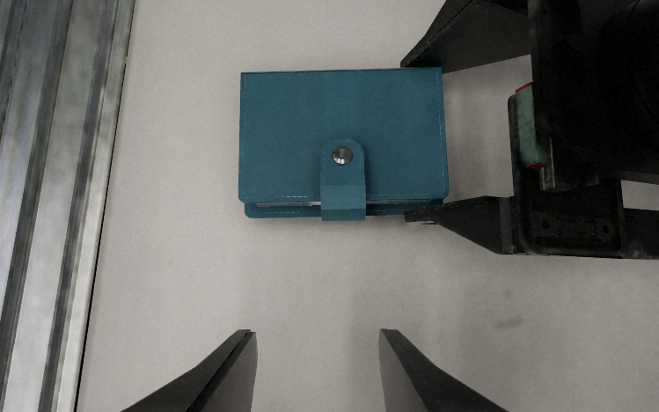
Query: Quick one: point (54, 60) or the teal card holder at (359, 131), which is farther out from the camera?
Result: It would be point (54, 60).
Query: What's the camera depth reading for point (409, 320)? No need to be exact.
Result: Depth: 0.26m.
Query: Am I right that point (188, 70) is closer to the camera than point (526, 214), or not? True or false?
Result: false
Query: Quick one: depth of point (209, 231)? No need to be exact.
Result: Estimated at 0.27m.
